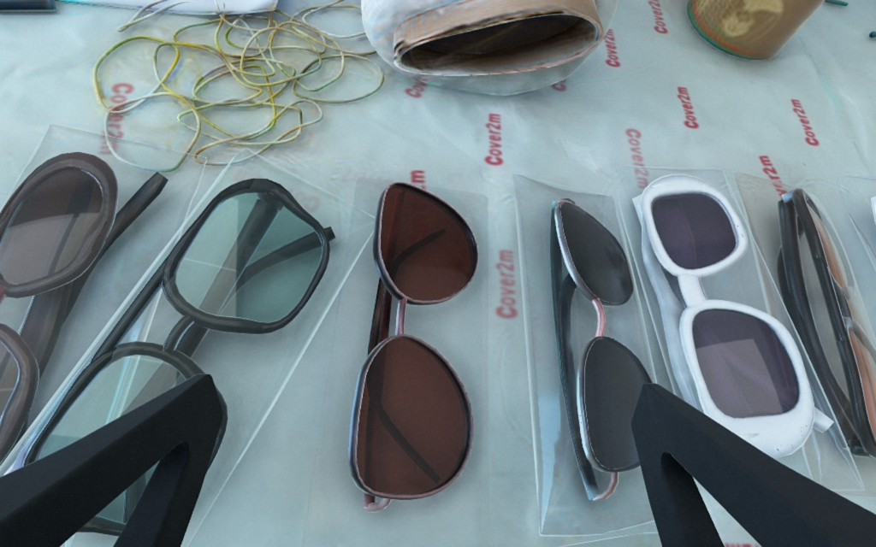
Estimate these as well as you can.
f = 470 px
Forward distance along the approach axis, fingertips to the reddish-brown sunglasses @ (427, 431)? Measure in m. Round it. It's 0.05m.
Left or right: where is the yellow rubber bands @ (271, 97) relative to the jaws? Going by the photo, left.
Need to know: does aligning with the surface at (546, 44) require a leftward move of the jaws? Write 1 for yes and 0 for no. 0
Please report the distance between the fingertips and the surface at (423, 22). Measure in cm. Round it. The surface at (423, 22) is 21cm away.
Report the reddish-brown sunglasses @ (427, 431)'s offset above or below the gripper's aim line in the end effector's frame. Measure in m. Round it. Go 0.07m down.
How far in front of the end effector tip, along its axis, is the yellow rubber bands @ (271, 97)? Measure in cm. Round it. 19cm ahead.
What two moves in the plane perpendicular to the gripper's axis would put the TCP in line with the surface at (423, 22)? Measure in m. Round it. It's 0.01m left and 0.07m up.
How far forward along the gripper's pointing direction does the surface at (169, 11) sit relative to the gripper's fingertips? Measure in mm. Roughly 235mm.
